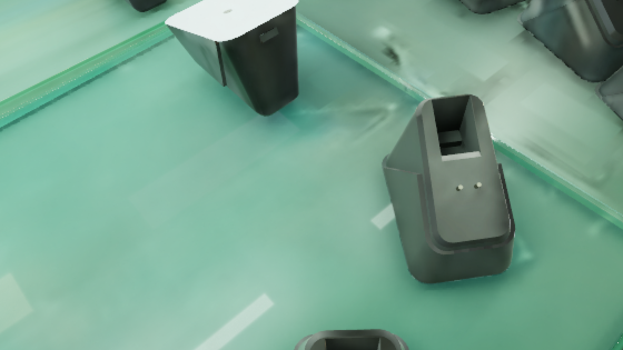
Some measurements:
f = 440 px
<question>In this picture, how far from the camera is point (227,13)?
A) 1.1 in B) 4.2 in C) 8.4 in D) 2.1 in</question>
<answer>C</answer>
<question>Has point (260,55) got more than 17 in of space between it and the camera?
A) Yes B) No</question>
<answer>B</answer>
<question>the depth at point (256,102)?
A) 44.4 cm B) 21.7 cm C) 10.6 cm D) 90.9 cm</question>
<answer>B</answer>
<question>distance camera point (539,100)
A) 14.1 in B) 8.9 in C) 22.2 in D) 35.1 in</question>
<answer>B</answer>
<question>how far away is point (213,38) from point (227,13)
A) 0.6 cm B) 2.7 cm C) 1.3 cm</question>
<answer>B</answer>
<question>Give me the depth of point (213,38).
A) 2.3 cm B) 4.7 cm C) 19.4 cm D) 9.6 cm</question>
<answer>C</answer>
